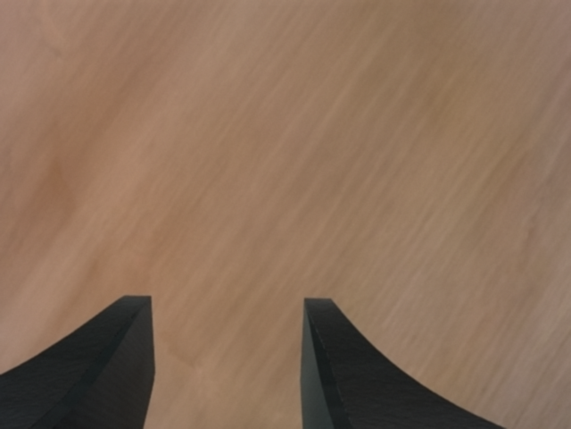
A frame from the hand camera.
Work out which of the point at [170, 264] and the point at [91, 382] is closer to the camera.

Pretty sure it's the point at [91, 382].

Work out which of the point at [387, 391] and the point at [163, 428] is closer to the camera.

Pretty sure it's the point at [387, 391].

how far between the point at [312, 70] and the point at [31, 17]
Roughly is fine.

About 5 inches apart.

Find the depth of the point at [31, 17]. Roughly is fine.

It's about 10 inches away.

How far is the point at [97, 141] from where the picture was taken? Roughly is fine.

It's 10 inches away.

